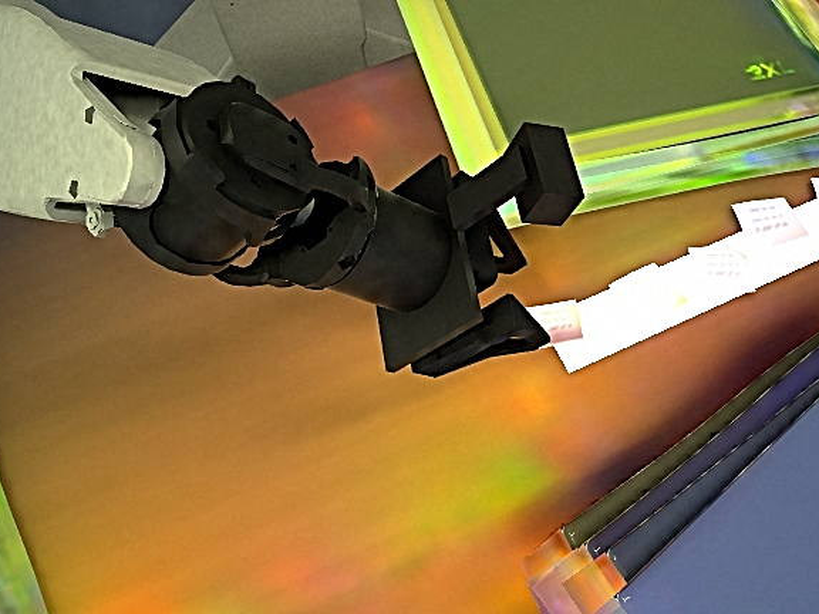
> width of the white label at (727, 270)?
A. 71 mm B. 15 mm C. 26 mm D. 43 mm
D
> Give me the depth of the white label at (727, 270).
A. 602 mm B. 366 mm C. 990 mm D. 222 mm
A
